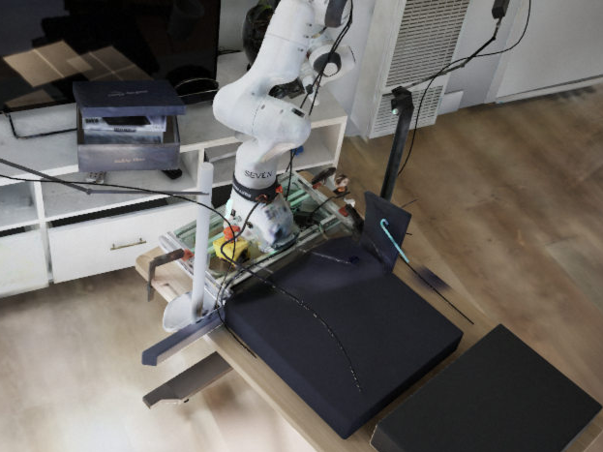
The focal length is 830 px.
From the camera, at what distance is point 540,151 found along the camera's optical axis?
3.97 metres

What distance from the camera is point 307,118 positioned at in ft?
6.66

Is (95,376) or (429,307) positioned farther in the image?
(95,376)

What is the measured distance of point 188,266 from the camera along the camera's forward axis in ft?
7.10

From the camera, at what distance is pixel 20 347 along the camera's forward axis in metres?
2.82

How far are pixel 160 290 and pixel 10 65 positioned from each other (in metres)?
0.93

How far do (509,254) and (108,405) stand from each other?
5.703ft

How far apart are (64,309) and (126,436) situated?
570 mm

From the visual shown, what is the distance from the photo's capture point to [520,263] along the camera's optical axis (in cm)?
341.6

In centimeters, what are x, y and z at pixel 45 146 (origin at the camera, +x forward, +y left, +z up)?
(263.3, 80.8, 25.1)

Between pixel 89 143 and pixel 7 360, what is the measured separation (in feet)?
2.62

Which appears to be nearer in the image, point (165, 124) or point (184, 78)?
point (165, 124)

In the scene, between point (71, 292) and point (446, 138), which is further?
point (446, 138)

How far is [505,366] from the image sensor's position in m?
2.02

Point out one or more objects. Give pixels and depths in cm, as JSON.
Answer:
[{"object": "dark blue box", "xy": [89, 101], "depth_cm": 252.0}]

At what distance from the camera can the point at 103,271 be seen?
2.94 m

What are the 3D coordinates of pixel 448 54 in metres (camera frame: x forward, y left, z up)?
(3.557, -0.632, 0.735)

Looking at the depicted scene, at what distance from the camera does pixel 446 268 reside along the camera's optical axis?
3.34m
